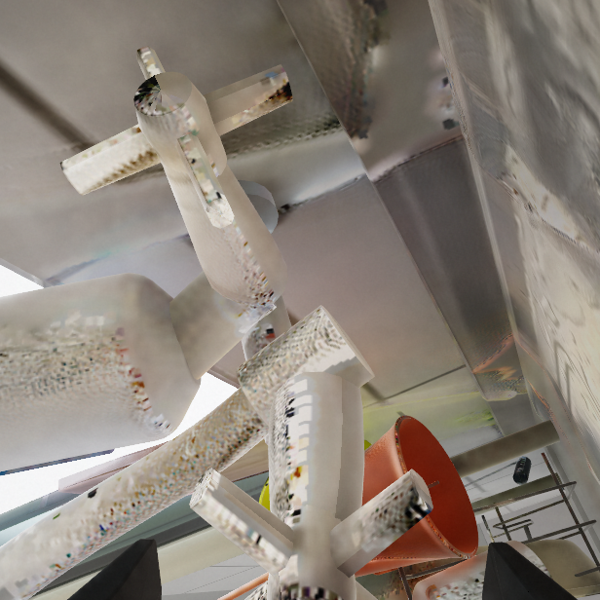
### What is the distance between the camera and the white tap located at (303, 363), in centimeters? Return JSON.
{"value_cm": 15.6}

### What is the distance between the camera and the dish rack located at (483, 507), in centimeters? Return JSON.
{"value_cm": 39.6}

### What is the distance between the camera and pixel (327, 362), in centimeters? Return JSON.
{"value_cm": 15.5}

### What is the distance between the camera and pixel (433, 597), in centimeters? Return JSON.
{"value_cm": 29.9}

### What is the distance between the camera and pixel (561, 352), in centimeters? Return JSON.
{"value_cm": 25.7}

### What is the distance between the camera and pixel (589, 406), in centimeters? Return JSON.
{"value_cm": 25.1}

